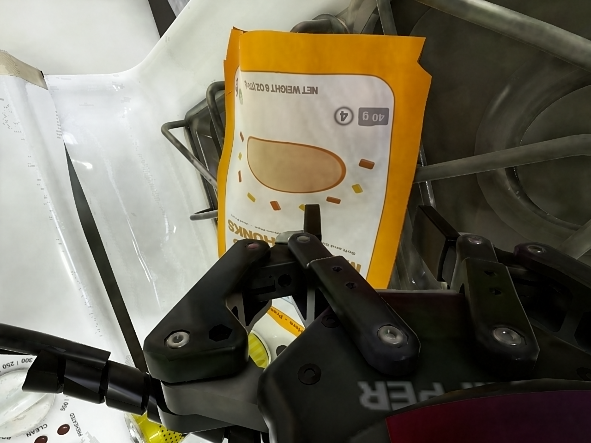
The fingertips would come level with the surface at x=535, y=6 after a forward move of 26 mm.
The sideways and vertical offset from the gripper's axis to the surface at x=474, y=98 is 63 mm right and 59 mm up.
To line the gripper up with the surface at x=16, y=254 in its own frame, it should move 284 mm left and 72 mm down.
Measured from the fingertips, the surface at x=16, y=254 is 305 mm away.
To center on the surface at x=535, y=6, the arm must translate right.
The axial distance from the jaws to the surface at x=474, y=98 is 39 mm.
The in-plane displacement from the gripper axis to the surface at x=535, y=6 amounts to 77 mm right and 100 mm up.
